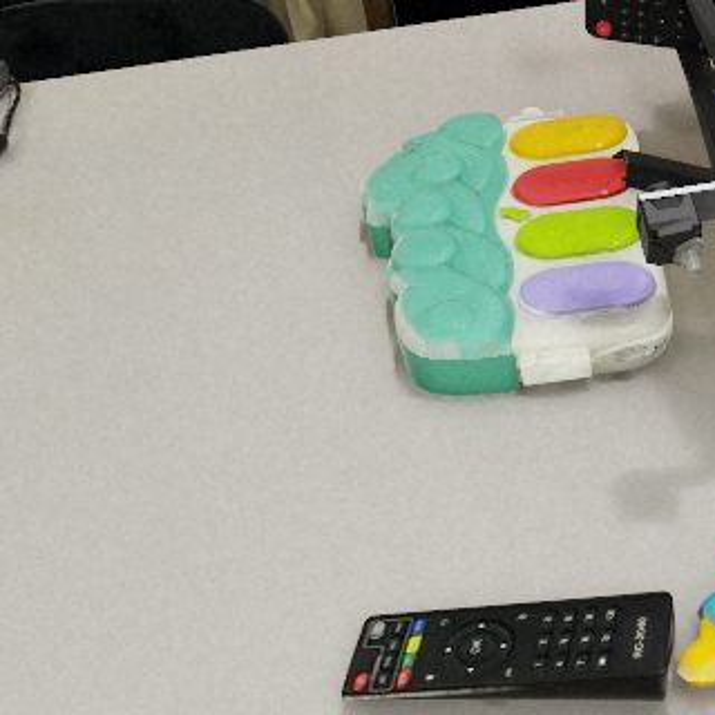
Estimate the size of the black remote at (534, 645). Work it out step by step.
Real size ≈ 14.8 cm
Edges: (355, 645), (677, 645)
Apparent size = 677 - 355 = 322 px
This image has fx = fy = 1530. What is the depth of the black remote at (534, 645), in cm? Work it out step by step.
Depth = focal length · real size / apparent size = 1530 · 14.8 / 322 = 70.3 cm
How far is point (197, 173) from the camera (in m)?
1.088
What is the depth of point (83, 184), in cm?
109.3
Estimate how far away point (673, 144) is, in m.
1.046
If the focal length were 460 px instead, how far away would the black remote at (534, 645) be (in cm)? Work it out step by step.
Depth = focal length · real size / apparent size = 460 · 14.8 / 322 = 21.1 cm
